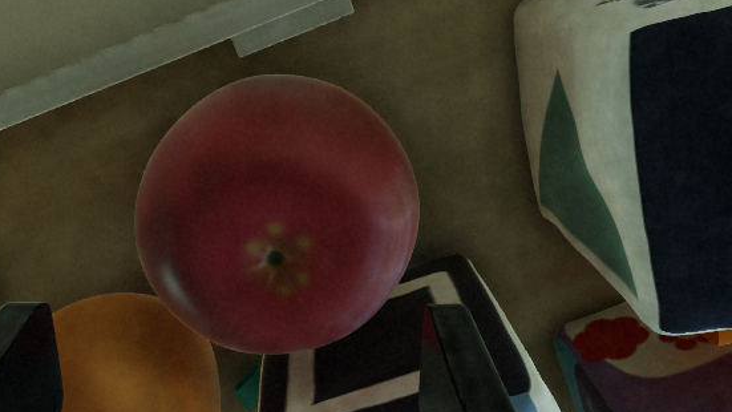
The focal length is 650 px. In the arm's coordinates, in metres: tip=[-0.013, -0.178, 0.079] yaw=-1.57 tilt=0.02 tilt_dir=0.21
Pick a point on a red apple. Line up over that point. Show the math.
Red apple: at (276, 182)
Spot straight below the gripper: (260, 243)
Gap right in the image: about 0.004 m
Gap up in the image: about 0.015 m
Image right, in the arm's axes = (cos(yaw), sin(yaw)) = (cos(-1.57), sin(-1.57)) = (0.001, -1.000)
Image up, in the arm's axes = (-sin(yaw), cos(yaw)) = (1.000, 0.001)
Move = gap right * image right + gap up * image up = 0.004 * (0.001, -1.000) + 0.015 * (1.000, 0.001) = (0.015, -0.004) m
New position = tip + move = (-0.013, -0.178) + (0.015, -0.004) = (0.002, -0.182) m
Distance to move = sqrt(0.015^2 + (-0.004)^2) = 0.016 m
Lined up to begin with (within 0.02 m)? 0.016 < 0.02, so yes
